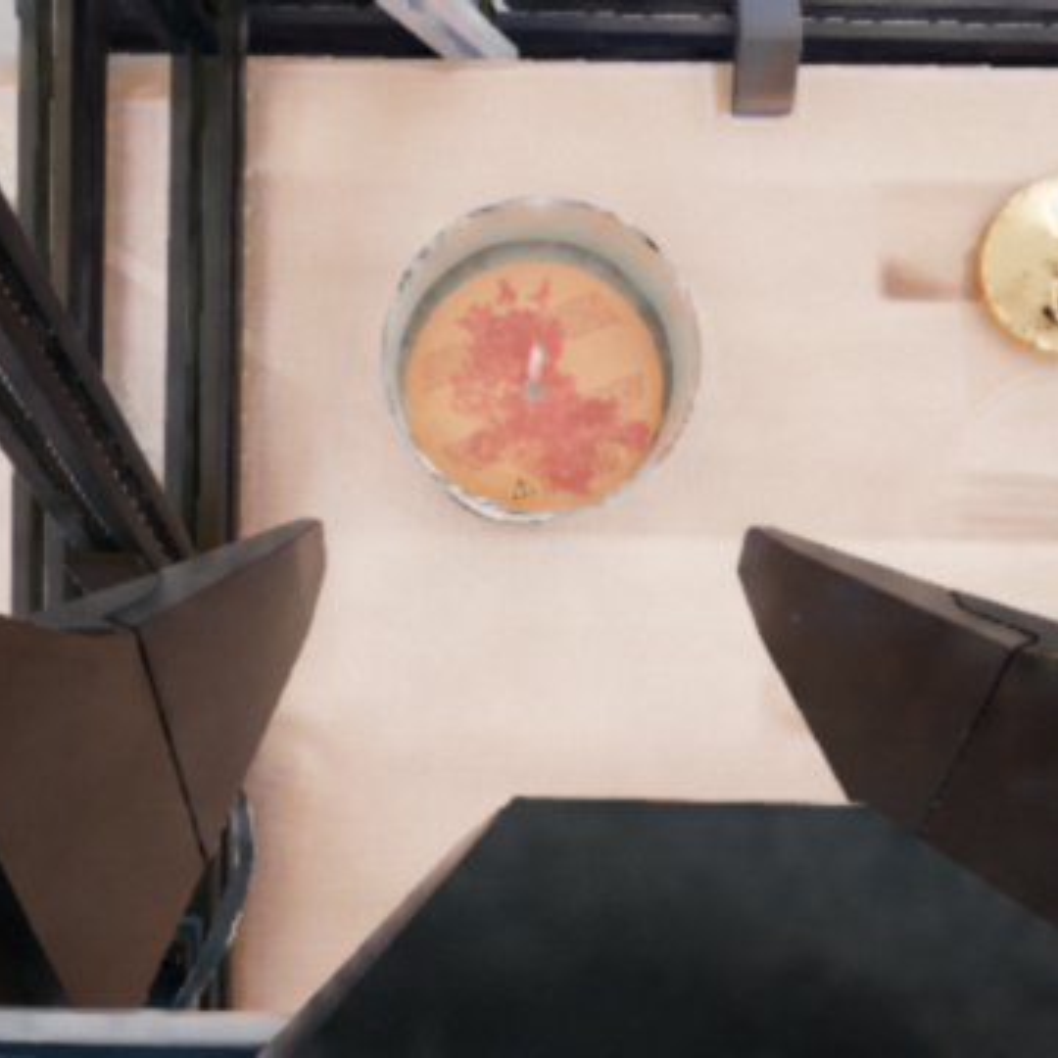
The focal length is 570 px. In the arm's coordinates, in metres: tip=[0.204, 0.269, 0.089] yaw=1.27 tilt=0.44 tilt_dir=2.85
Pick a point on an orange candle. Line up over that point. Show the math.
Orange candle: pixel (474, 248)
Spot straight below the gripper: (509, 541)
Error right in the image ≈ -0.014 m
Error up in the image ≈ 0.078 m
Image right, in the arm's axes = (cos(yaw), sin(yaw)) = (cos(1.27), sin(1.27)) = (0.296, 0.955)
Image up, in the arm's axes = (-sin(yaw), cos(yaw)) = (-0.955, 0.296)
Move = error right * image right + error up * image up = -0.014 * (0.296, 0.955) + 0.078 * (-0.955, 0.296) = (-0.079, 0.010) m
New position = tip + move = (0.204, 0.269) + (-0.079, 0.010) = (0.125, 0.279) m
Length of the move = sqrt((-0.079)^2 + 0.010^2) = 0.080 m
Lined up before the move (within 0.02 m)? 0.080 >= 0.02, so no
